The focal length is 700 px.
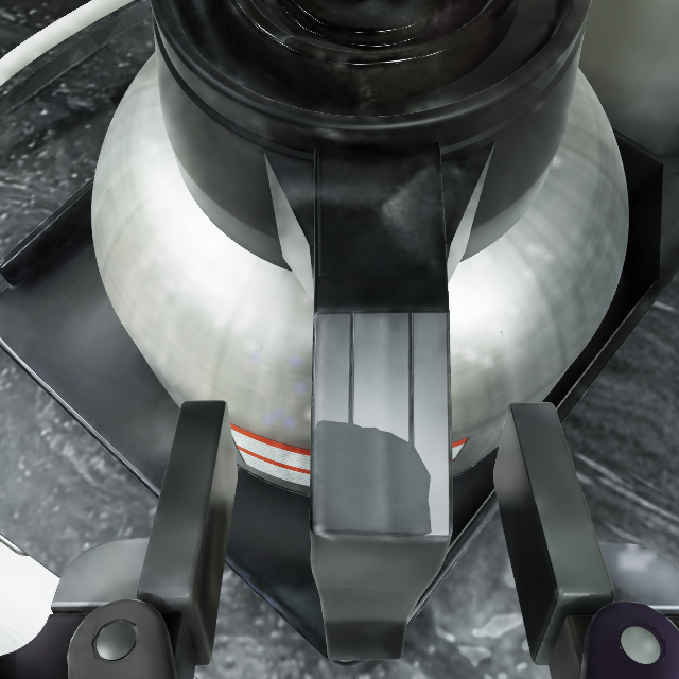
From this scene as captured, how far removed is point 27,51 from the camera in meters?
0.321

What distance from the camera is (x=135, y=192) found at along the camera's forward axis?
0.599 ft

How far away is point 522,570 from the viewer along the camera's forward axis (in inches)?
4.36

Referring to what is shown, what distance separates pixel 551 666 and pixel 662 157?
243 mm

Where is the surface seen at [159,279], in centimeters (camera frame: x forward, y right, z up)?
(17.8, -4.6, 1.5)

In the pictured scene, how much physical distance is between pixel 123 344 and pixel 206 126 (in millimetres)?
168

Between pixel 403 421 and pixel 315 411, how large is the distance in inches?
0.58

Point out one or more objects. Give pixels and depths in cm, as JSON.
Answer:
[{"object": "silver coffee pot", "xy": [301, 289], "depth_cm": 16.6}]

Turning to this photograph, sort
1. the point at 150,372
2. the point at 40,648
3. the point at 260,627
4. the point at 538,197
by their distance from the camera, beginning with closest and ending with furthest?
1. the point at 40,648
2. the point at 538,197
3. the point at 260,627
4. the point at 150,372

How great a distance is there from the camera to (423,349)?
119 mm

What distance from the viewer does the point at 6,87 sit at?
0.359m

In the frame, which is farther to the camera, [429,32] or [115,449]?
[115,449]

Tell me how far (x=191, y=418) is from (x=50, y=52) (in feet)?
1.072

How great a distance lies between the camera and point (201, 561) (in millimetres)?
97

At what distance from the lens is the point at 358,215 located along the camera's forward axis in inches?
4.92

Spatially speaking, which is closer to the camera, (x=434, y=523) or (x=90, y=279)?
(x=434, y=523)

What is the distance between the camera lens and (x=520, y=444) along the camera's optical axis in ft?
0.367

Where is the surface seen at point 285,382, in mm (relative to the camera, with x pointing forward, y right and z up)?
(173, -13, -11)
